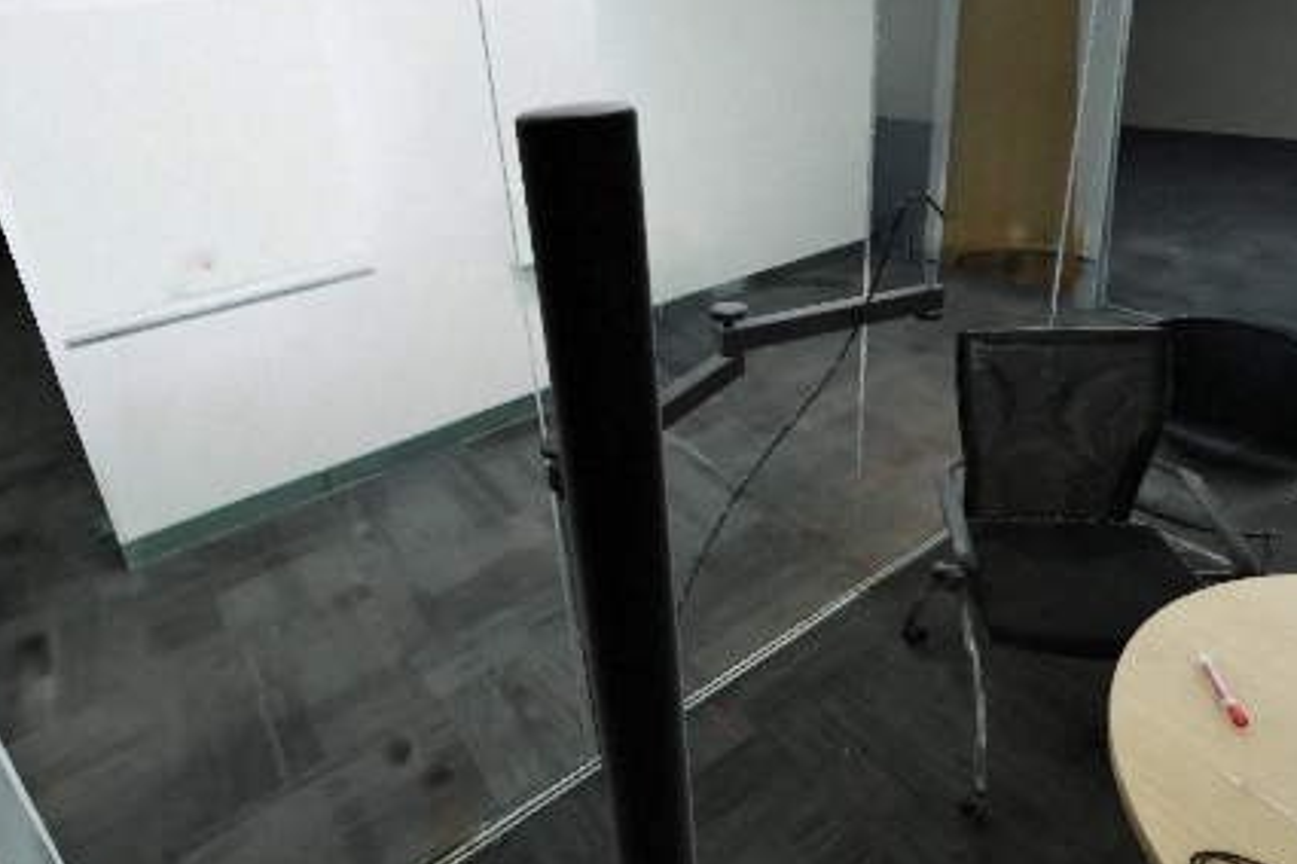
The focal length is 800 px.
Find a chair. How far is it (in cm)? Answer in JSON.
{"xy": [1045, 520], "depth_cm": 192.7}
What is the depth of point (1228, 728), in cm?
110.1
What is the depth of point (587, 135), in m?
0.17
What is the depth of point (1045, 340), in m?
1.87
